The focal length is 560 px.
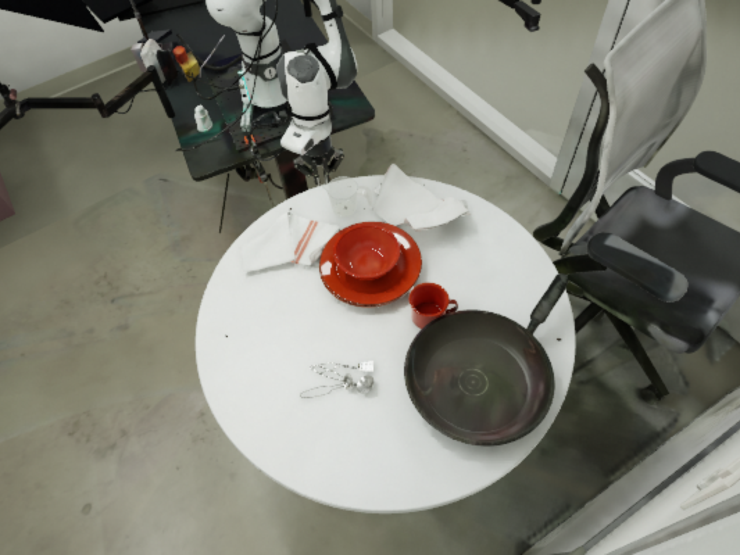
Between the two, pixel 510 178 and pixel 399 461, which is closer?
pixel 399 461

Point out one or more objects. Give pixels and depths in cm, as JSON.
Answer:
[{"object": "office chair", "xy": [649, 90], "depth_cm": 139.0}, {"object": "red mug", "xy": [429, 300], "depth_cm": 136.7}, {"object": "white towel", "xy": [425, 211], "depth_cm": 149.3}, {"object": "black frying pan", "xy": [469, 351], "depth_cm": 129.6}]

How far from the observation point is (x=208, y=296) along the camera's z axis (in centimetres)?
141.8

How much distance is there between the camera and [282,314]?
4.523ft

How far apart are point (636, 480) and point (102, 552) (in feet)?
5.41

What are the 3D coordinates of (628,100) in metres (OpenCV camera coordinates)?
(0.594, -0.408, 1.314)

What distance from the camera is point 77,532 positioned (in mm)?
1802

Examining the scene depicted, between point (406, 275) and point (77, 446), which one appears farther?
point (77, 446)

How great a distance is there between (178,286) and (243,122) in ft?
3.08

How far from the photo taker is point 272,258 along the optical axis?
144.6 centimetres

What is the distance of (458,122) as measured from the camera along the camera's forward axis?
2.80m

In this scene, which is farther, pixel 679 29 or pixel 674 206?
pixel 674 206

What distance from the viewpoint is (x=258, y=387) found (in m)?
1.27

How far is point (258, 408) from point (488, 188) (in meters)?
1.68

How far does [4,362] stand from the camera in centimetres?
216.3

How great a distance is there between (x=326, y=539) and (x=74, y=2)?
2097mm

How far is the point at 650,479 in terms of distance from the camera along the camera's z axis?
144.0cm

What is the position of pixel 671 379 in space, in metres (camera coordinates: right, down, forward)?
(1.061, 0.360, 2.017)
